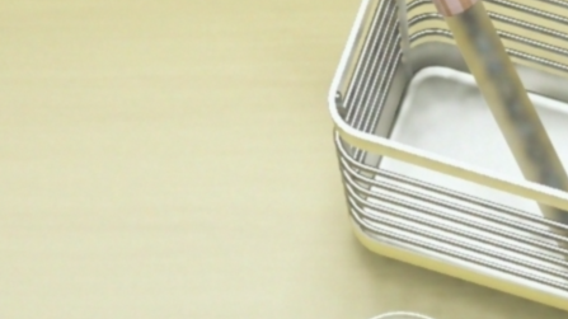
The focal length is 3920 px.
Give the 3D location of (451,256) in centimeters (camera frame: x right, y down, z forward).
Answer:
(5.3, 3.1, 123.9)

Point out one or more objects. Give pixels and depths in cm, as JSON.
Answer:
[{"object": "pink striped utensil", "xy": [492, 65], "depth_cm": 120.7}, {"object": "silver wire basket", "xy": [460, 190], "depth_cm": 127.0}]

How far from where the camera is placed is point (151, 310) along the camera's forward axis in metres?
1.26

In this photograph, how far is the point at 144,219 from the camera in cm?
127.4

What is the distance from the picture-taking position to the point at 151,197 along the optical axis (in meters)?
1.28

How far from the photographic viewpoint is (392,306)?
4.131ft

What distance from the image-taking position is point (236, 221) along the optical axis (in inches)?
50.10

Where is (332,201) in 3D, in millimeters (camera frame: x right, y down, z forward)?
(16, 14, 1275)

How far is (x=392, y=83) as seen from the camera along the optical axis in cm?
126.4

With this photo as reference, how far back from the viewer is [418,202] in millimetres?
1269

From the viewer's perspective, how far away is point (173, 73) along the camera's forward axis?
129.5 centimetres
